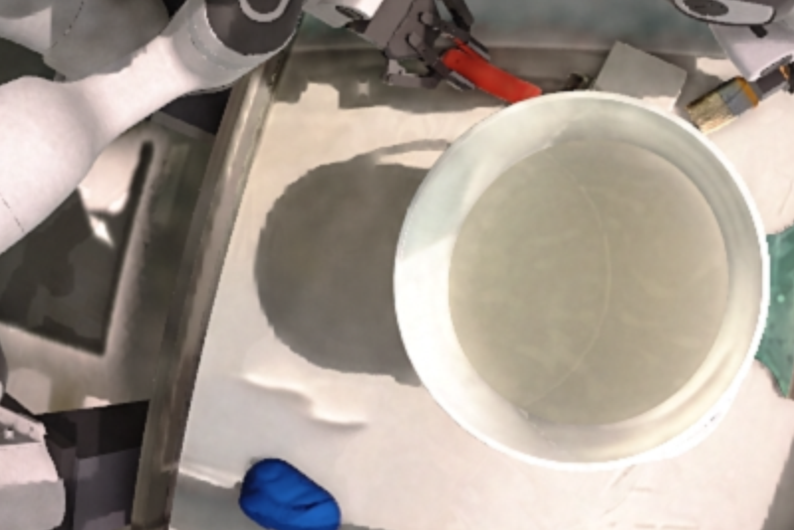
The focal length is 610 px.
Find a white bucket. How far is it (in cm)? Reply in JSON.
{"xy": [592, 231], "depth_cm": 47.7}
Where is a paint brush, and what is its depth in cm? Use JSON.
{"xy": [735, 92], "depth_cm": 62.0}
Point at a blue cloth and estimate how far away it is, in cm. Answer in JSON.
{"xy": [312, 505], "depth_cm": 65.0}
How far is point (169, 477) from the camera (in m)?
0.738
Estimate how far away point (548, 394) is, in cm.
47.0
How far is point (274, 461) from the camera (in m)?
0.690
